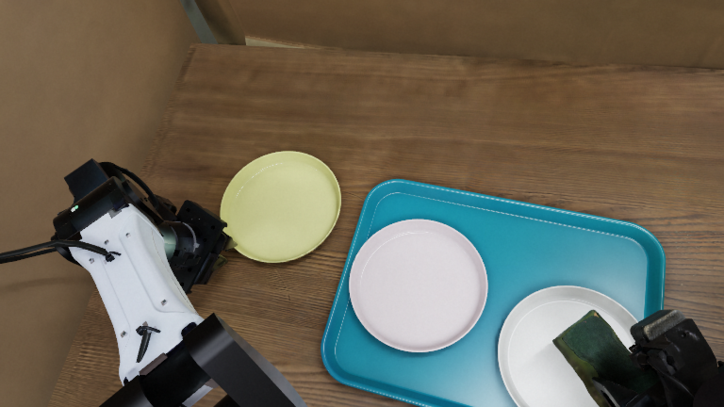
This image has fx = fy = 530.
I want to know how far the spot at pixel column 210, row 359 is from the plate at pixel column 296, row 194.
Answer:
49.1 cm
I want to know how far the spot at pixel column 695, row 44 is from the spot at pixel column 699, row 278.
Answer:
35.3 cm
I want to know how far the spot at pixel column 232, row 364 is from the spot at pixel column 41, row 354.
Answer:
51.0 cm
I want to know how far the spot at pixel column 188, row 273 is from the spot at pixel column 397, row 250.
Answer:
28.3 cm
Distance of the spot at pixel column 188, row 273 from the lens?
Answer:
64.5 cm
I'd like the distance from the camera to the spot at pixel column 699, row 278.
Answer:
69.1 cm
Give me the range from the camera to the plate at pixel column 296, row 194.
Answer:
81.5 cm
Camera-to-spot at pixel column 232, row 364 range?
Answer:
34.2 cm
